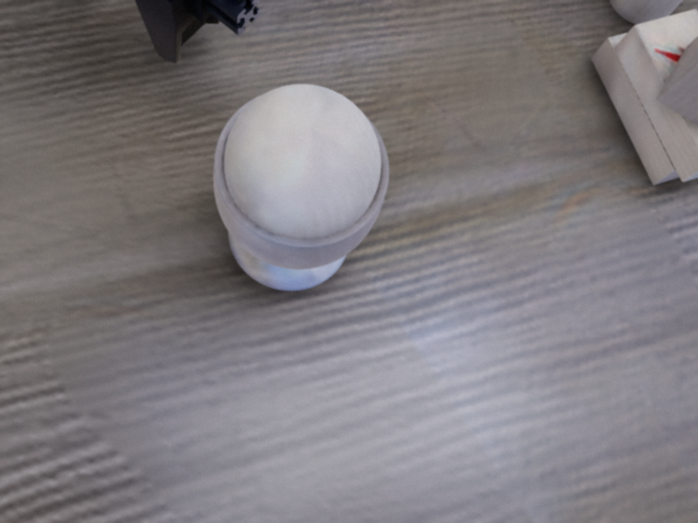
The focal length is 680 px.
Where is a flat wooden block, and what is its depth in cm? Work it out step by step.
Location: (621, 95)
Edges: (606, 39), (659, 183)
Span in pixels = √((659 - 606)² + (183 - 39)²) = 153 px
Real span ≈ 6.1 cm
Distance from the camera = focal length × real span / span in pixels = 680 × 6.1 / 153 = 27.1 cm
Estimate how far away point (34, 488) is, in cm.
20.6
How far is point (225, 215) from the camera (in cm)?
18.6
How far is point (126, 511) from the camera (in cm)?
20.8
